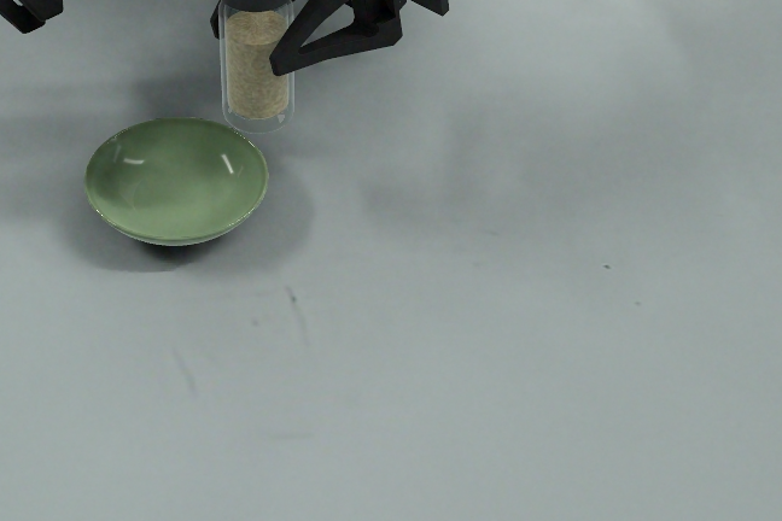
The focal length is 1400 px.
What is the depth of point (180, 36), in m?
0.89
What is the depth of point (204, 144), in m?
0.80
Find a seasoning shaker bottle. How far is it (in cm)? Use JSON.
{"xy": [273, 101], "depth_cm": 72.8}
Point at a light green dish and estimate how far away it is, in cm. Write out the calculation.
Position in the image: (179, 156)
Endpoints: (83, 181), (267, 181)
Size in pixels = 267 - 83 = 184 px
Real size: about 10.0 cm
Distance = focal length * real size / size in pixels = 1400 * 10.0 / 184 = 76.1 cm
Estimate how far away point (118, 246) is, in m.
0.76
